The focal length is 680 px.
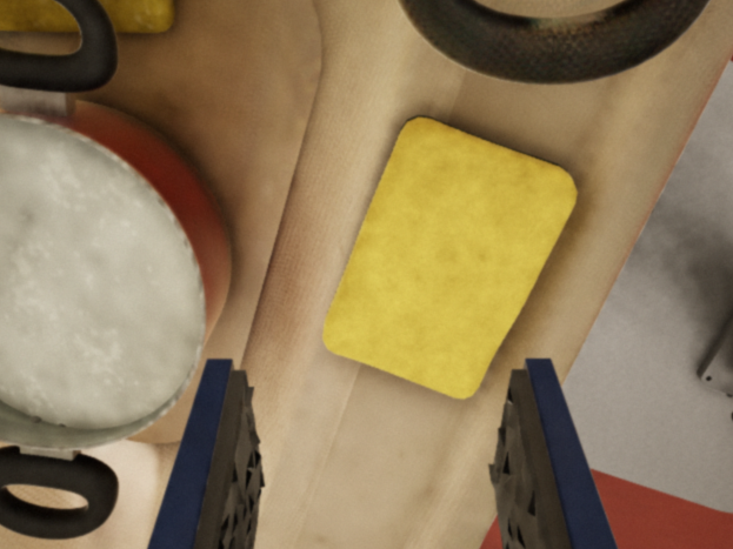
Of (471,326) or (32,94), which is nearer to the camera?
(471,326)

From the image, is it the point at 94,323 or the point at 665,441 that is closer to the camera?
the point at 94,323

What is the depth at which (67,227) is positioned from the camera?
0.345m

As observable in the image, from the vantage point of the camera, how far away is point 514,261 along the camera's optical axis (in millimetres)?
266

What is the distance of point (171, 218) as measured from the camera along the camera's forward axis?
31.9 cm

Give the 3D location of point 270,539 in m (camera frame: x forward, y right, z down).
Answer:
(0.364, -0.051, 0.141)

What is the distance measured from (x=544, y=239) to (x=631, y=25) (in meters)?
0.108

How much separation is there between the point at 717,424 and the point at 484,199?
0.761 meters

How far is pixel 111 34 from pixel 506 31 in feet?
0.670

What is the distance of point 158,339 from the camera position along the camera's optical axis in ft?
1.167

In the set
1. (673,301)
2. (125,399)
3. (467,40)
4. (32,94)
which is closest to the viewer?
(467,40)

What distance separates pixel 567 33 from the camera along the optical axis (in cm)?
16.6

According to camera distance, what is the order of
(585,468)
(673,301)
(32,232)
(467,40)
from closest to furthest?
(585,468), (467,40), (32,232), (673,301)

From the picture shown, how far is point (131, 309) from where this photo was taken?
35.3 cm

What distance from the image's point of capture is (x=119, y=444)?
462 mm

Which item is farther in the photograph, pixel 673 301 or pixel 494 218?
pixel 673 301

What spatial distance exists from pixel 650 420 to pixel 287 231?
664 millimetres

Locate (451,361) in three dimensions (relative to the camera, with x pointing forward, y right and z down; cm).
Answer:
(28.7, 3.6, 3.7)

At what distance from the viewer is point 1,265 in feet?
1.194

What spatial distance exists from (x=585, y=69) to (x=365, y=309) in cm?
14.0

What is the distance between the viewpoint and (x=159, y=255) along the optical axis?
33.8cm

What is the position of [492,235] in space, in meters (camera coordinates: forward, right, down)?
(0.263, 0.048, -0.015)

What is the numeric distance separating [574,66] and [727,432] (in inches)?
33.43
